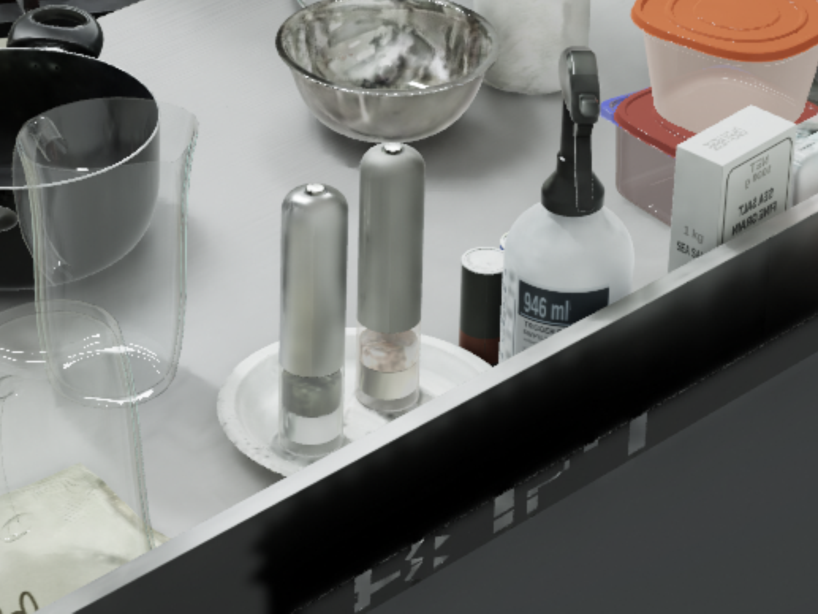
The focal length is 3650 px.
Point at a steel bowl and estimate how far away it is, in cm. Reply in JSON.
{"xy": [340, 49], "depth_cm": 329.3}
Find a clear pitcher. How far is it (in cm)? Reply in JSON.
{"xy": [111, 247], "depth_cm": 272.4}
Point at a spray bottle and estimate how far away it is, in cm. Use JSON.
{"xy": [554, 276], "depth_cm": 276.9}
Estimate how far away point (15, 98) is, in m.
3.125
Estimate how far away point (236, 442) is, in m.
2.738
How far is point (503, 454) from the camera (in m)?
2.716
